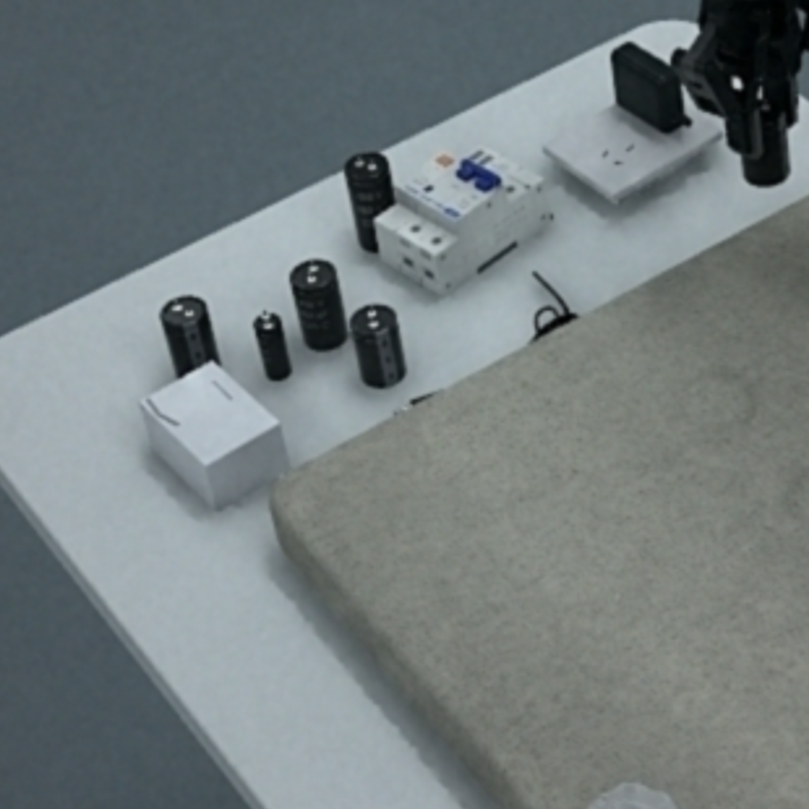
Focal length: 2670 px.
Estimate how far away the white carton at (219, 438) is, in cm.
167.8
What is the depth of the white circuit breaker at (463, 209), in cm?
176.4
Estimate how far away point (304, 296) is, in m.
1.677
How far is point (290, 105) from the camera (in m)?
3.146
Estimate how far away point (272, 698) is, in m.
1.484
